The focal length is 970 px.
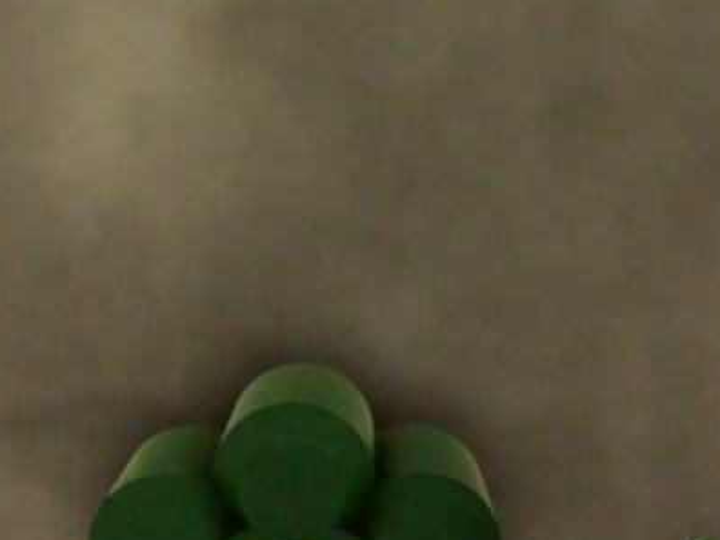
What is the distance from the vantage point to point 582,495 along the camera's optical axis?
4.50 inches

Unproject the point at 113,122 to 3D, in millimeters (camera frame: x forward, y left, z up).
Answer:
(107, 27, 16)

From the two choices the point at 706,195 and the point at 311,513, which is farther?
the point at 706,195

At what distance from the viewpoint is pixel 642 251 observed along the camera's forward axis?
0.360 feet

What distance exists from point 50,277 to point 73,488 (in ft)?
0.08

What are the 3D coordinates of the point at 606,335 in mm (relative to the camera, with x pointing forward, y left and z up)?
(111, -28, -8)

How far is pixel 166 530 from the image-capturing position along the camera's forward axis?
8.1 centimetres

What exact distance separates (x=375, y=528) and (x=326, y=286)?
0.117ft

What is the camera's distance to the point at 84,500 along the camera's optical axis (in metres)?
0.11

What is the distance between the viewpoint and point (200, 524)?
0.08 m

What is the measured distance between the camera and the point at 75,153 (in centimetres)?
10.8

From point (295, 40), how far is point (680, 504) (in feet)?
0.23

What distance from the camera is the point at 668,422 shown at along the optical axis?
0.11 meters

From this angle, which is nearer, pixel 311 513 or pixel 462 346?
pixel 311 513

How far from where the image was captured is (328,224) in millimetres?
109

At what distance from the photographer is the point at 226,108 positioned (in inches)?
4.22

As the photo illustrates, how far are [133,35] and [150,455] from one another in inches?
1.81

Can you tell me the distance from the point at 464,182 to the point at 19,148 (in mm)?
49

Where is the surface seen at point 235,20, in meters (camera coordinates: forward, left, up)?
(0.106, 0.013, 0.027)

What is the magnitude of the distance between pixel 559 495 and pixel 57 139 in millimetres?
70

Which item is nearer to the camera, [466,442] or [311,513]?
[311,513]
